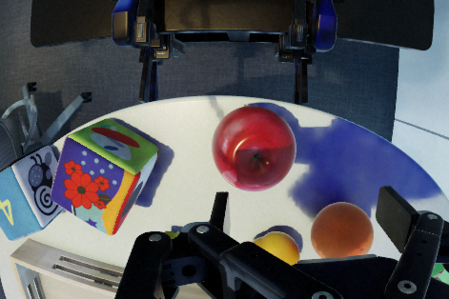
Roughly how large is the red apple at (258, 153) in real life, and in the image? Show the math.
True size ≈ 7.6 cm
Opposite edges: (223, 118), (284, 179)
Size in the image = √((284 − 223)² + (179 − 118)²) = 86 px
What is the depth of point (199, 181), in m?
0.317
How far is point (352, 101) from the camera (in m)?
1.354
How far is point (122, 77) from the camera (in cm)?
128.2
